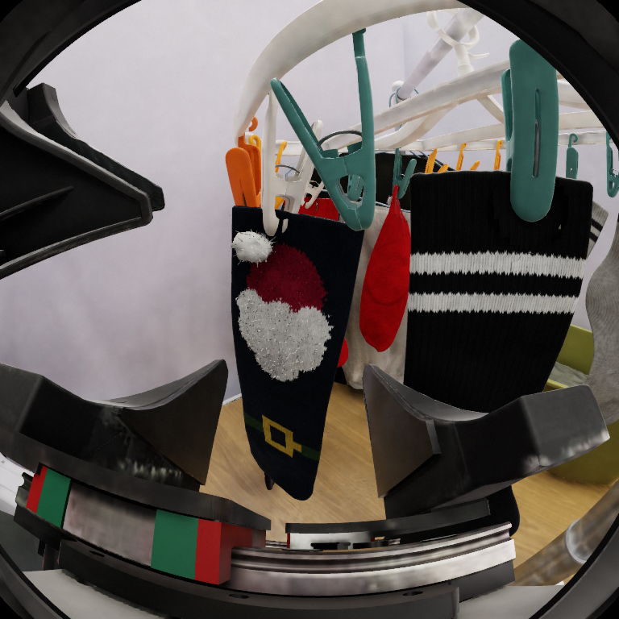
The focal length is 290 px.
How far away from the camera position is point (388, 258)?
0.385 meters

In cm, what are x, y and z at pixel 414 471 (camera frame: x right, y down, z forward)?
(3.1, 4.8, 7.3)

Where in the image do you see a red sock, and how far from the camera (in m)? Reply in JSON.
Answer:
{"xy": [383, 320], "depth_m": 0.414}

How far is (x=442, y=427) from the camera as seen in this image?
6.2cm

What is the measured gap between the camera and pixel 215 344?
1.692 feet

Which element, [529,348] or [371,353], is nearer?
[529,348]

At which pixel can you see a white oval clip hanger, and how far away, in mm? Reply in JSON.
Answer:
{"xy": [533, 155], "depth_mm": 58}

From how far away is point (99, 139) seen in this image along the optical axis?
0.274 metres

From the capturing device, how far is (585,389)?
1.37 inches

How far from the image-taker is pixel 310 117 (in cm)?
47.9

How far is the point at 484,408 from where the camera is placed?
101mm

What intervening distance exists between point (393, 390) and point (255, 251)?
8.2 centimetres

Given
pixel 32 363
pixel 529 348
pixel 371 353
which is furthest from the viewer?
pixel 371 353

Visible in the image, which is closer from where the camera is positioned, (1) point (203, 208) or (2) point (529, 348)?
(2) point (529, 348)

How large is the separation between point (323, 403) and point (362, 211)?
108 millimetres

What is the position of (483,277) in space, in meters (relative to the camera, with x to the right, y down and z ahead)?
(0.056, -0.010, 0.082)

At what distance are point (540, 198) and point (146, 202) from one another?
5.36 inches

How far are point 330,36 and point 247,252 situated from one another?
9.3cm

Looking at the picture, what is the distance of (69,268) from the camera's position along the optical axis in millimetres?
306
